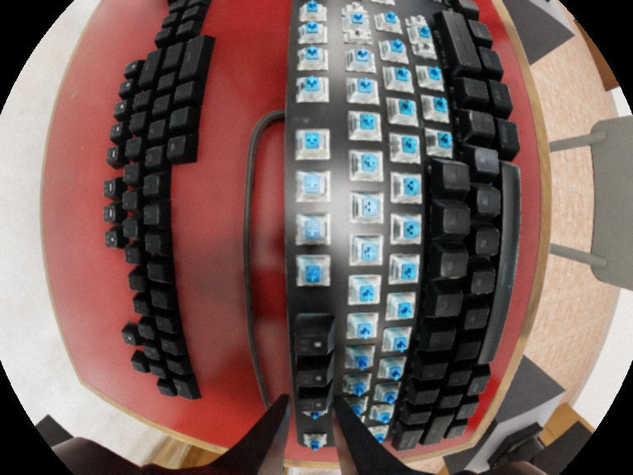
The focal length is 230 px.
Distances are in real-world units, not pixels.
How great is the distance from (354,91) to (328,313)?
10.5 centimetres

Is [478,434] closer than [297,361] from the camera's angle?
No

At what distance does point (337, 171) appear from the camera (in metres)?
0.10

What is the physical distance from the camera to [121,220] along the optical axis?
0.12 meters

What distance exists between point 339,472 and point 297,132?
124.6 cm

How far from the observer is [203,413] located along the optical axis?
14.5 centimetres

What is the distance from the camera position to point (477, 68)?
78 mm

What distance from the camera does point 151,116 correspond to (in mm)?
114

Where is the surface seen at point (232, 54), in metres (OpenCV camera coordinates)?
(-0.054, -0.119, 0.113)

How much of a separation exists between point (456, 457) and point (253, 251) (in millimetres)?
370

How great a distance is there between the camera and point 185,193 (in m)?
0.12

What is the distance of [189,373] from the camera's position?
0.14 m

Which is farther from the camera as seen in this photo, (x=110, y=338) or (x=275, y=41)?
(x=110, y=338)

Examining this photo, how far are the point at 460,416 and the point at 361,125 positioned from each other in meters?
0.18

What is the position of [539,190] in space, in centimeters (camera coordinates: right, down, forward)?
(15.8, -3.4, 11.0)

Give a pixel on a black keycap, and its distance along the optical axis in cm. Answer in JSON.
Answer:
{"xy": [453, 221], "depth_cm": 8.8}

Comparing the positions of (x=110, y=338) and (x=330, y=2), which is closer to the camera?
(x=330, y=2)

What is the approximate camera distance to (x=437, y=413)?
0.10 meters
